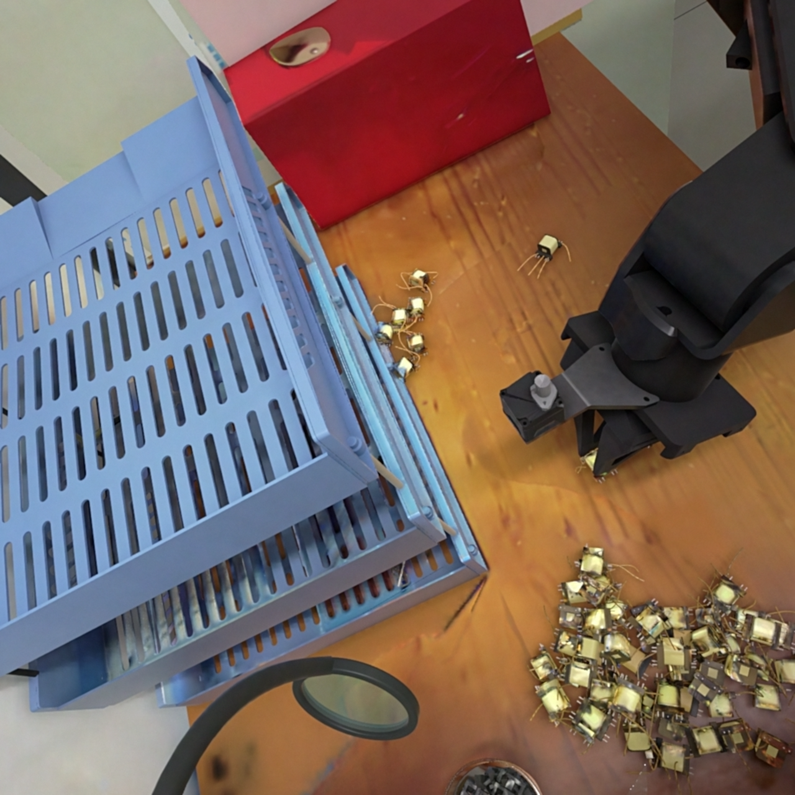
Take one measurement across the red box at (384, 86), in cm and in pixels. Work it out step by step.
Real size ≈ 27.3 cm
Endpoints: (260, 149), (524, 16)
Size in the image = √((524 - 260)² + (149 - 16)²) = 296 px
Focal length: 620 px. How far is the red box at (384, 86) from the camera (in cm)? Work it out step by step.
Distance = focal length · real size / size in the image = 620 · 27.3 / 296 = 57.2 cm
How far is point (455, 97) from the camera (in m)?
0.617
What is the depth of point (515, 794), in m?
0.370
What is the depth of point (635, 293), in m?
0.326
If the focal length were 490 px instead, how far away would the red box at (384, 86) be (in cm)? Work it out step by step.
Distance = focal length · real size / size in the image = 490 · 27.3 / 296 = 45.2 cm
